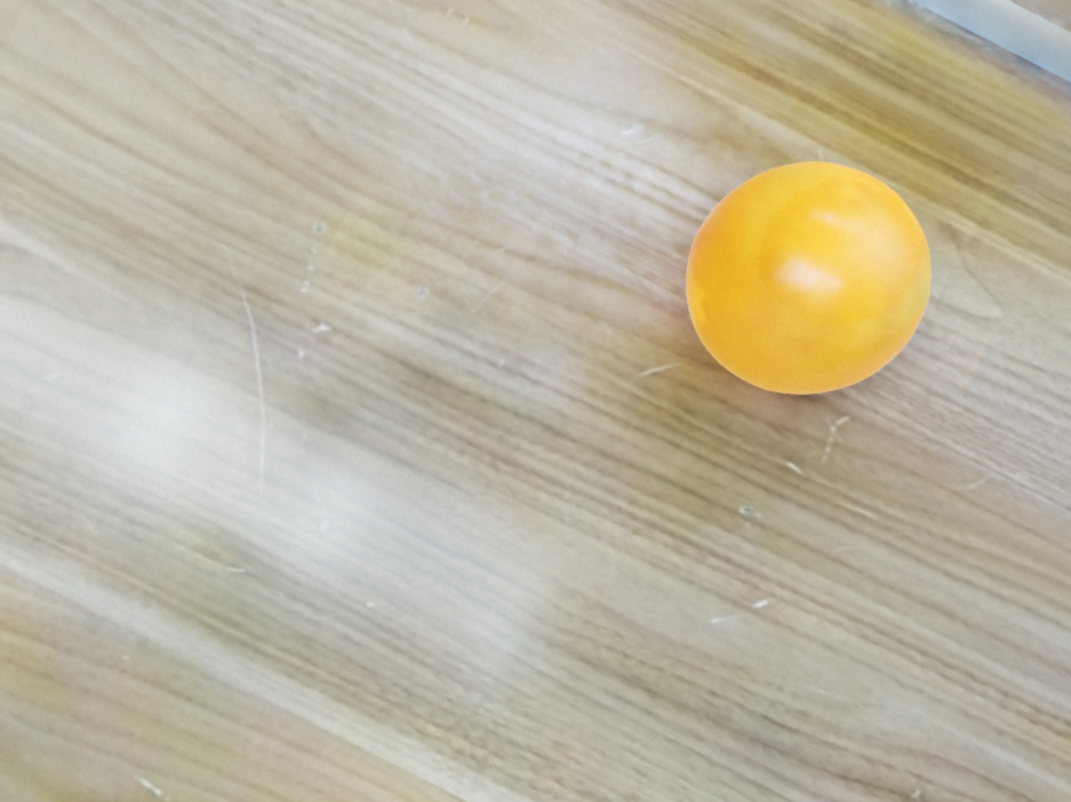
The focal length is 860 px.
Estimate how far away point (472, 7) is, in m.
0.327
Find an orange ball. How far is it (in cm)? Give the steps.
Position in the image: (800, 303)
Edges: (808, 161), (808, 393)
Apparent size = 393 - 161 = 232 px
Physical size ~ 7.3 cm
Distance from the camera = focal length * physical size / apparent size = 860 * 7.3 / 232 = 27.1 cm
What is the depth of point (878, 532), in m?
0.328
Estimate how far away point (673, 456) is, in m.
0.326
